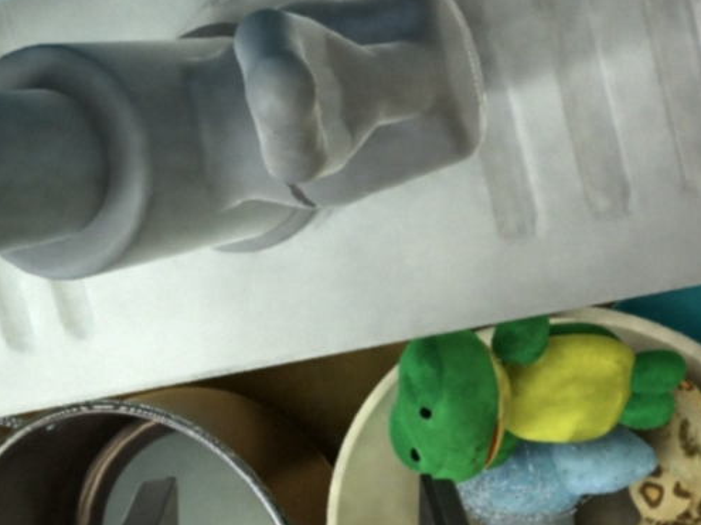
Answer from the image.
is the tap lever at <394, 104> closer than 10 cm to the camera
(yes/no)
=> no
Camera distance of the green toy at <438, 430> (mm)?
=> around 236 mm
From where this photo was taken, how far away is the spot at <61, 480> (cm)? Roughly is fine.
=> around 35 cm
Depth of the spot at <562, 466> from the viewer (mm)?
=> around 268 mm
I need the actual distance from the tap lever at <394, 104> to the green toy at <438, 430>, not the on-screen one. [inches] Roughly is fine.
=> around 5 in
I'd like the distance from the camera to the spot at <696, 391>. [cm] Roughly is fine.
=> around 28 cm
